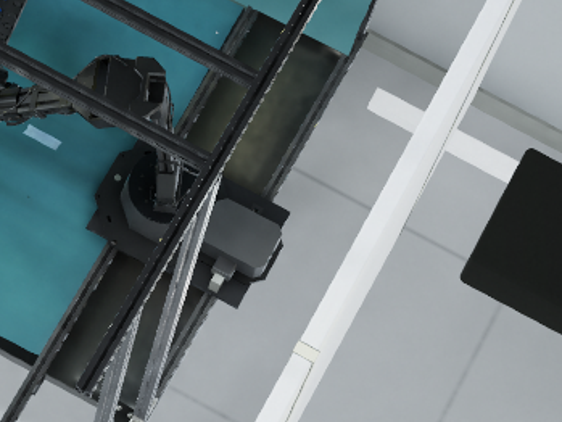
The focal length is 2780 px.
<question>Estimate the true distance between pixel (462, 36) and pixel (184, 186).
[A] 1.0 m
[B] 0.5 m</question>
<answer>[A] 1.0 m</answer>
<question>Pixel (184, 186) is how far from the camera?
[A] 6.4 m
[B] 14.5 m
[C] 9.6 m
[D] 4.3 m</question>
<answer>[D] 4.3 m</answer>
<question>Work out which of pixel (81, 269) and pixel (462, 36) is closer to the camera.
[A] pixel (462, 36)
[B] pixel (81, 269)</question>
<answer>[B] pixel (81, 269)</answer>
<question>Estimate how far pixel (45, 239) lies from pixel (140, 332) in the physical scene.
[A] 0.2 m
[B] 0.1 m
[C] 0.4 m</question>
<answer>[A] 0.2 m</answer>
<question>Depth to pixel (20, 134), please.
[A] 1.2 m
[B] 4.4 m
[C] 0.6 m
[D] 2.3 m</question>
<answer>[B] 4.4 m</answer>
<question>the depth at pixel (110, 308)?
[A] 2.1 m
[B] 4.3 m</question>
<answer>[B] 4.3 m</answer>
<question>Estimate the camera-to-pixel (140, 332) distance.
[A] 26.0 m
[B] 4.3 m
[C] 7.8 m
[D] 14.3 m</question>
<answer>[B] 4.3 m</answer>
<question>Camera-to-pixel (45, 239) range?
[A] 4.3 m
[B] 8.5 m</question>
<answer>[A] 4.3 m</answer>
